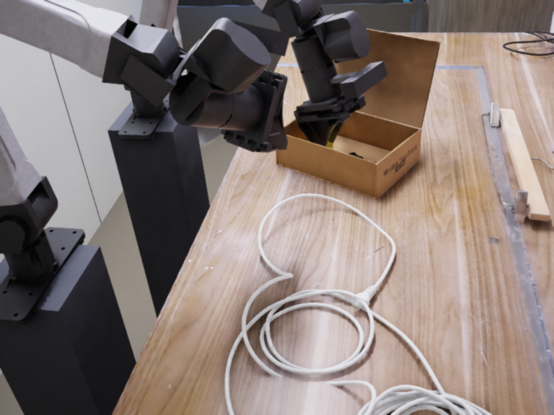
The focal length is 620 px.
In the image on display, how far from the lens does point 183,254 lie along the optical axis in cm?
143.0

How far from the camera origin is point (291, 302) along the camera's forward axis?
818 millimetres

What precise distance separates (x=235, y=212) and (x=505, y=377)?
0.476 meters

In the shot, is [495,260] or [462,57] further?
[462,57]

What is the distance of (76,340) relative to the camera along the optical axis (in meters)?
0.891

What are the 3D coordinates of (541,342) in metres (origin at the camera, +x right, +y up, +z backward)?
(0.315, -0.161, -0.734)

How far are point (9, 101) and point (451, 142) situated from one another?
1362mm

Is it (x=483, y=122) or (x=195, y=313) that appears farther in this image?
(x=483, y=122)

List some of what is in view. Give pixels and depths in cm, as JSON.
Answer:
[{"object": "black power cord", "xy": [544, 54], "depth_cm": 137.0}, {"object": "long wooden clip hanger", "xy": [535, 210], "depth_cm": 89.9}, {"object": "white ethernet cable", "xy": [358, 305], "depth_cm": 78.5}]

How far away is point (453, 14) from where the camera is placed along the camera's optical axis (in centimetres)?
267.0

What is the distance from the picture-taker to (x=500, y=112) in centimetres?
116.8

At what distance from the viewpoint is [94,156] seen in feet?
7.863

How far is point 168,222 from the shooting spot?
1.379 m

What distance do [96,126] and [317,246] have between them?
5.639 ft

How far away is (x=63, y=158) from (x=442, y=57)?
137.2 centimetres

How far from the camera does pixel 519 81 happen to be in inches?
51.23

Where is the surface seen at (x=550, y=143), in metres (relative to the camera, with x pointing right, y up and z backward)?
(0.485, 0.113, -1.093)
